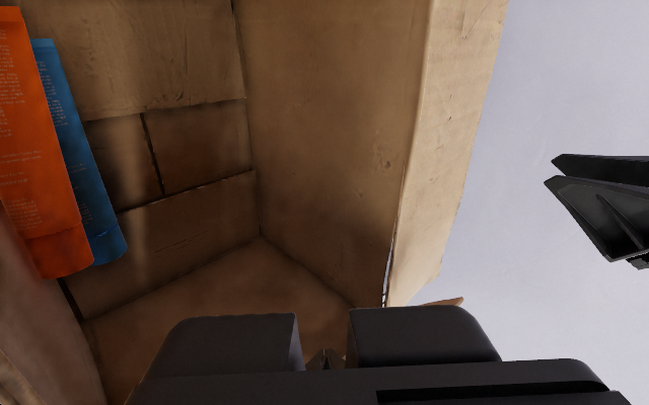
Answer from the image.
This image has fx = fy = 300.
pixel (144, 8) in-plane gripper correction: Left 119 millimeters and up 167 millimeters.
tool tip to pixel (144, 8) along axis: 137 millimeters.
pixel (208, 197) horizontal side vs hand: Left.
pixel (102, 275) left-right relation to gripper: Left.
Image up/down needed from the tool axis for pixel (208, 197): Up.
